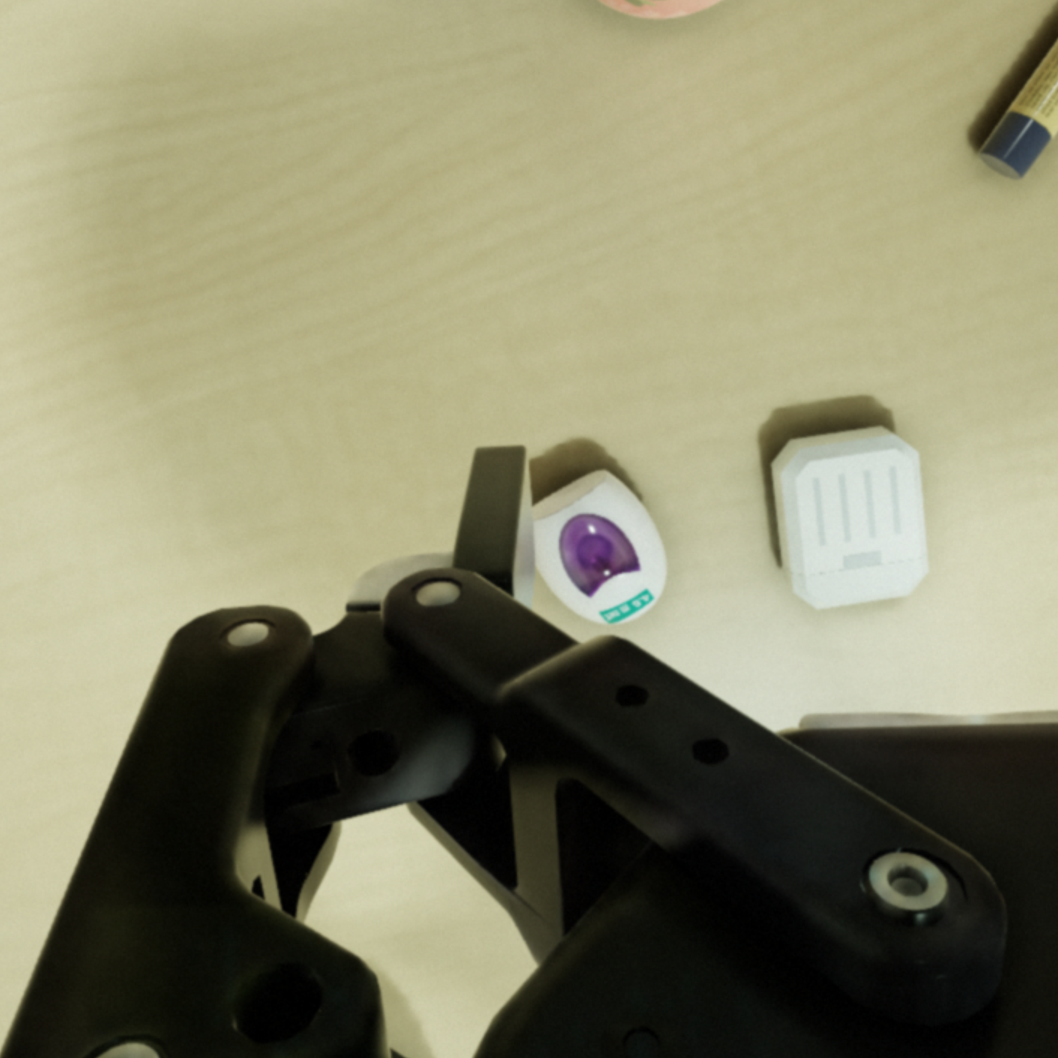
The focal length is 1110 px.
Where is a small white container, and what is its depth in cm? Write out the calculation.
Pixel: (574, 528)
Edge pixels: (563, 488), (636, 617)
Apparent size = √((636 - 563)² + (617 - 488)²) = 148 px
True size ≈ 4.7 cm
Distance = focal length · true size / apparent size = 1110 · 4.7 / 148 = 35.2 cm
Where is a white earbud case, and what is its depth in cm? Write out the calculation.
Pixel: (827, 492)
Edge pixels: (841, 431), (860, 602)
Apparent size = √((860 - 841)² + (602 - 431)²) = 172 px
True size ≈ 5.4 cm
Distance = focal length · true size / apparent size = 1110 · 5.4 / 172 = 34.8 cm
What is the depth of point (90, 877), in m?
0.082
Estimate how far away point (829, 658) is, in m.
0.378
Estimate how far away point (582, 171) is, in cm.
34.4
